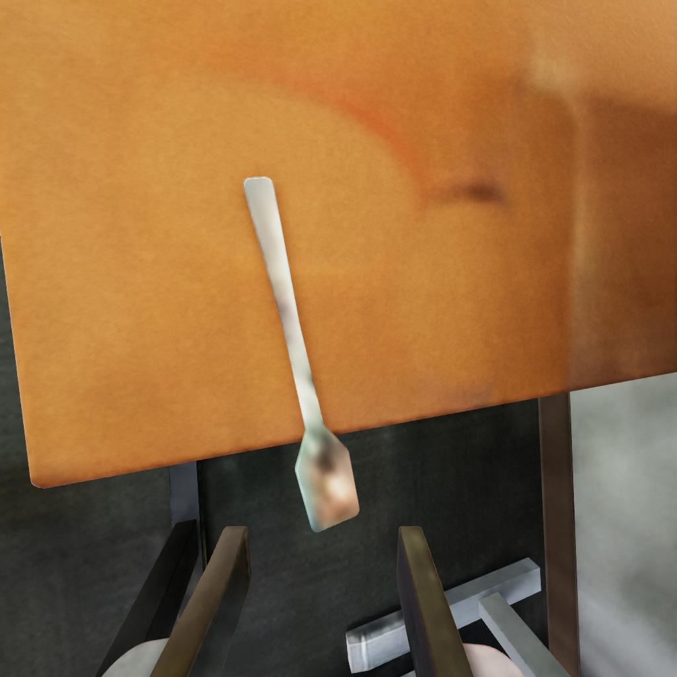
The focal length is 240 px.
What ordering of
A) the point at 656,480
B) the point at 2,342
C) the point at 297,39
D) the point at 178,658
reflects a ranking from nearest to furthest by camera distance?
1. the point at 178,658
2. the point at 297,39
3. the point at 2,342
4. the point at 656,480

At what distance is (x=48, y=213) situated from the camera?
0.081 metres

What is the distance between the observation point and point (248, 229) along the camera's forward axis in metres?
0.097

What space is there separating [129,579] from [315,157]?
924 mm

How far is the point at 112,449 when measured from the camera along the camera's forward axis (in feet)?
0.284

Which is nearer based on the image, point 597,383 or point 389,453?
point 597,383

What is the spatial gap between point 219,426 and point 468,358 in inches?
4.69

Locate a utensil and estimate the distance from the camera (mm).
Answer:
(320, 463), 103 mm

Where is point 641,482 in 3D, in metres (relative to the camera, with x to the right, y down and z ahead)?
(0.798, 0.378, 0.637)

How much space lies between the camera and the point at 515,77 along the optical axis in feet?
0.420

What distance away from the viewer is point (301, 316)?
0.102 meters

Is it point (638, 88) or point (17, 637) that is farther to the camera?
point (17, 637)

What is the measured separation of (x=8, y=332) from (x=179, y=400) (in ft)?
2.466

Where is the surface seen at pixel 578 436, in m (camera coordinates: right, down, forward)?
(0.759, 0.309, 0.767)

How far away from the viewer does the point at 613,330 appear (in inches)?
5.92

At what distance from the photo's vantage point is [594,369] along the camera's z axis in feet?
0.482

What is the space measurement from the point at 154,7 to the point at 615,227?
251 millimetres

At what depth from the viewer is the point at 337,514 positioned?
0.344 ft
